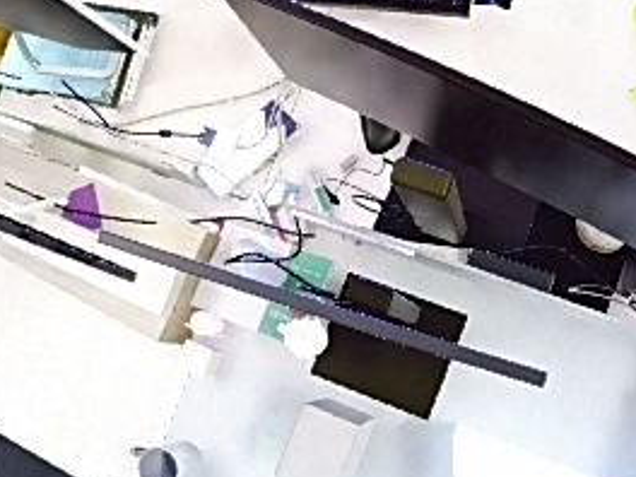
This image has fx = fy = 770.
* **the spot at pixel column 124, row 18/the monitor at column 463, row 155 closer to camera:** monitor at column 463, row 155
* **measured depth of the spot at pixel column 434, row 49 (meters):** 1.29
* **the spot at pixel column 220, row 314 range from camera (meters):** 1.23
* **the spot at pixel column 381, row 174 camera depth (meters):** 1.28
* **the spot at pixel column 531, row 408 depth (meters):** 1.17
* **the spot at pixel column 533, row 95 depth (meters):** 1.24
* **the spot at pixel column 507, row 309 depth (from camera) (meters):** 1.20
